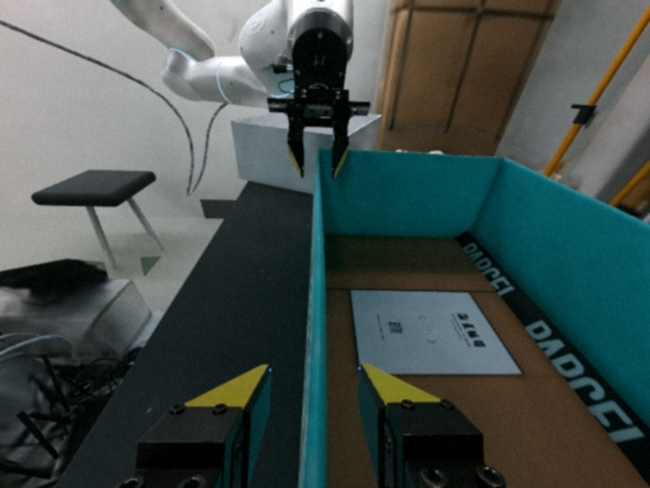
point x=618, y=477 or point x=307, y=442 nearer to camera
point x=307, y=442
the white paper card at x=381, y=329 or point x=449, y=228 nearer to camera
white paper card at x=381, y=329
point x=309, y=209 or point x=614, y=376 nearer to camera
point x=614, y=376
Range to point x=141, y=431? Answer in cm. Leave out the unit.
19.2
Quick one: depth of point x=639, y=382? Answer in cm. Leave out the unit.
20.7
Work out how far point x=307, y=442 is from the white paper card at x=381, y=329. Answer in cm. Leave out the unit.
21.6
